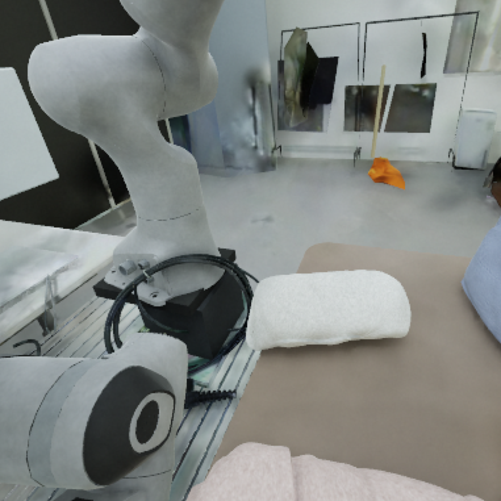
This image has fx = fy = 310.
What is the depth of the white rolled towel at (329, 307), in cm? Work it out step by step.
Physical size ≈ 21.3 cm
Endpoints: (249, 314), (408, 301)
Size in the image = √((408 − 249)² + (314 − 301)²) = 160 px
Depth = focal length × physical size / size in the image = 310 × 21.3 / 160 = 41.3 cm
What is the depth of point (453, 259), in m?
0.607
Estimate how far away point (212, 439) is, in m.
0.483
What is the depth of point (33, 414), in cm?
24.1
